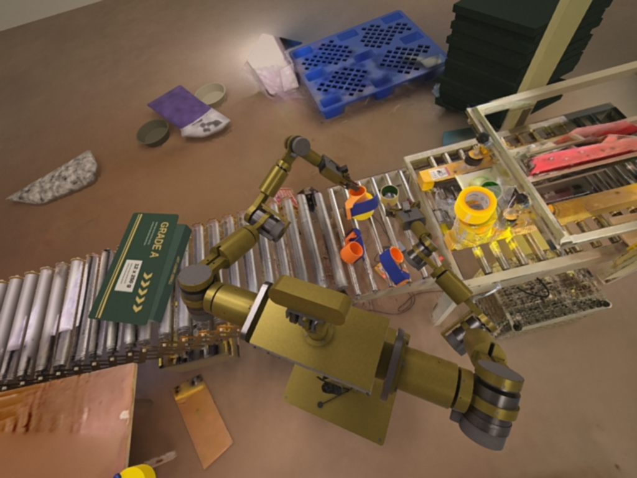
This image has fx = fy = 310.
Prompt: From where this photo was taken, how far away is the dark green carton @ 123,292? Report lengths in mm.
Response: About 1297 millimetres.

Prompt: How far is the surface at 341,351 from where the picture was taken? Report lengths in mm.
Response: Roughly 689 millimetres.

Prompt: More than 2000 millimetres between the camera and the yellow tape roll @ 473,214?
Response: Nope.

Prompt: Compared to the surface at 567,10, how much farther from the lens is the surface at 521,137? Report lengths in mm.
Response: The gap is 420 millimetres.

Prompt: How far from the camera would you say the surface at 510,176 is? Report lengths in mm.
Response: Depth: 1161 millimetres.

